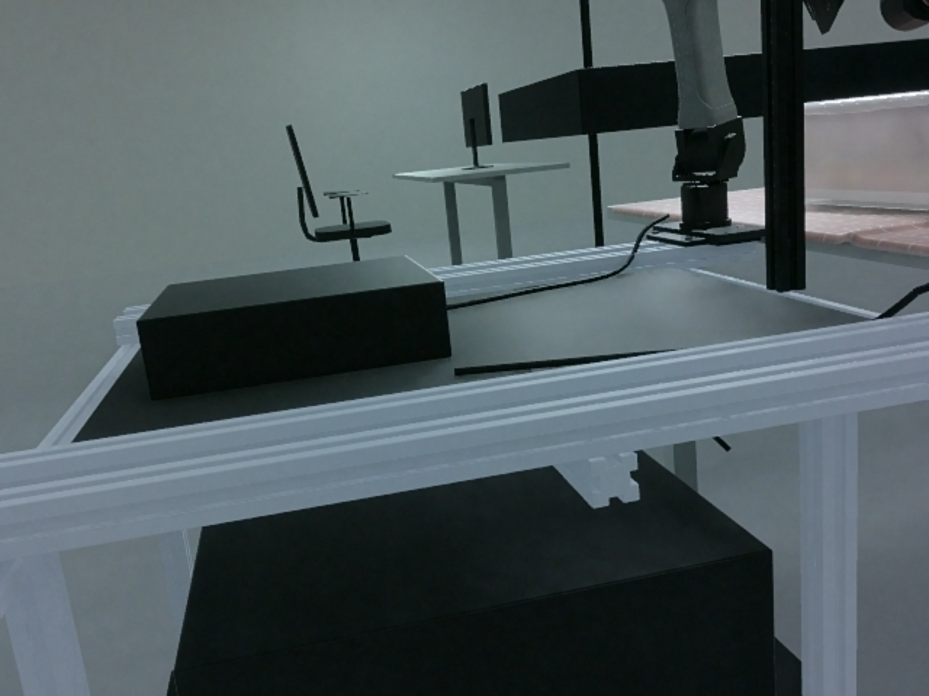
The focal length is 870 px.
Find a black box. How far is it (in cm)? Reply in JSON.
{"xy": [302, 329], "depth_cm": 74.0}
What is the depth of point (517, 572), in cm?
75.1
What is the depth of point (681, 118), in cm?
118.0
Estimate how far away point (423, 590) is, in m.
0.73
